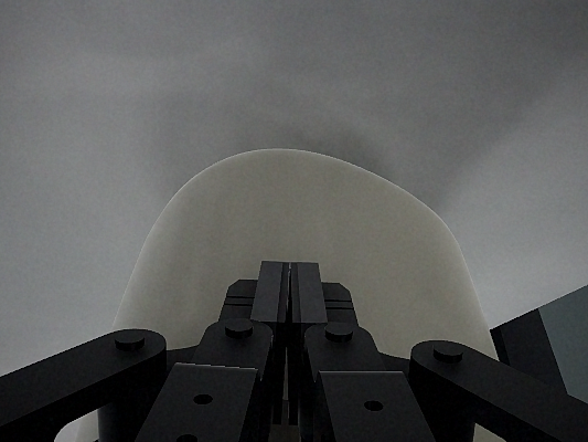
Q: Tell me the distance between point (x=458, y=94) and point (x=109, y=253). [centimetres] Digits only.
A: 18.1
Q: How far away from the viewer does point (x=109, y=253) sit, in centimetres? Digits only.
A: 32.1
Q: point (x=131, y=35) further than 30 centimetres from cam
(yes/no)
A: no
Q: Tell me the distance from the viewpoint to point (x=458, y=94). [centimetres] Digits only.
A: 25.9
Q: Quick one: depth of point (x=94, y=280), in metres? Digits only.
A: 0.333
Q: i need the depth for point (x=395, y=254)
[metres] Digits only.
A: 0.206
